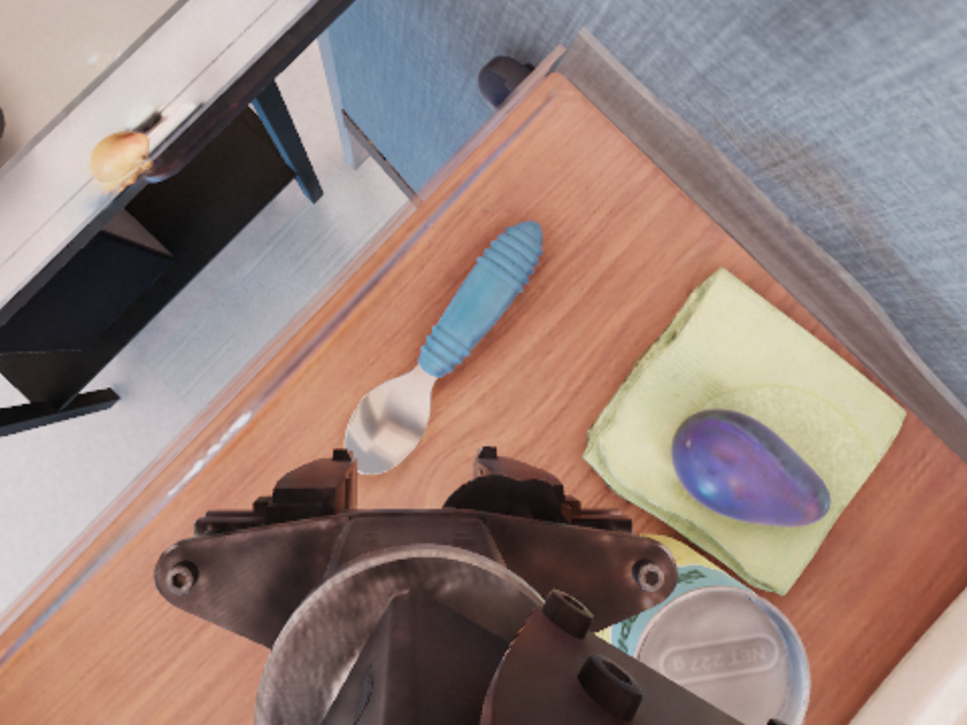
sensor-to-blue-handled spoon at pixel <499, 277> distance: 9.7 in
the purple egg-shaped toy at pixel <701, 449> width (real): 1.5 in
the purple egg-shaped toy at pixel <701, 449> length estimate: 2.6 in
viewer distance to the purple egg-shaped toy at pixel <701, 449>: 8.7 in
